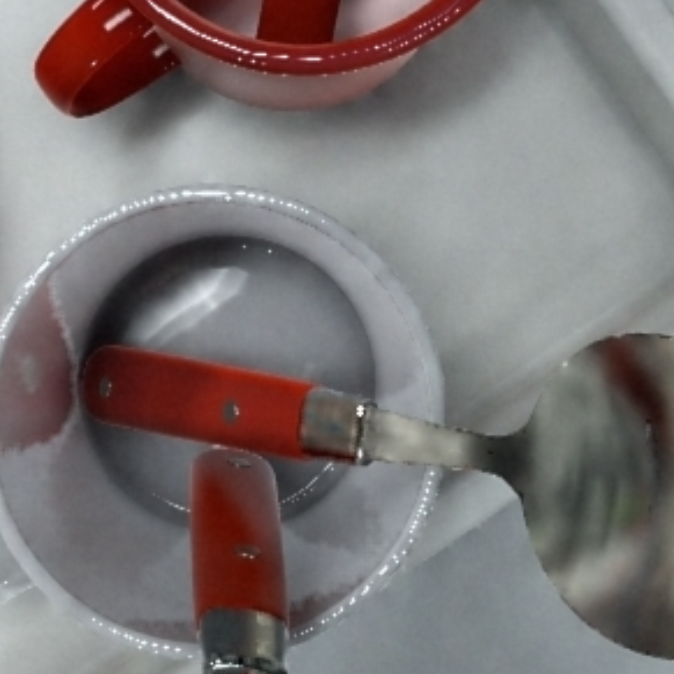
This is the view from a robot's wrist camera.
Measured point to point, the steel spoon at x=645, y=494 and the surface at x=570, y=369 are 2.1 centimeters apart.
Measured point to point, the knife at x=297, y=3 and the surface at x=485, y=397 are 10.8 centimeters apart.
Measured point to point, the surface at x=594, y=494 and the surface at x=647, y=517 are 1.0 centimeters apart.
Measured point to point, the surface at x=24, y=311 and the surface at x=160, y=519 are 9.7 centimeters apart.
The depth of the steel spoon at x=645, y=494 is 16.8 centimeters.
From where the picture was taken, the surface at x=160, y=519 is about 28.0 centimeters away.
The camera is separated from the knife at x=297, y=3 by 26.1 centimeters.
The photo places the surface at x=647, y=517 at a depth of 16.6 centimeters.
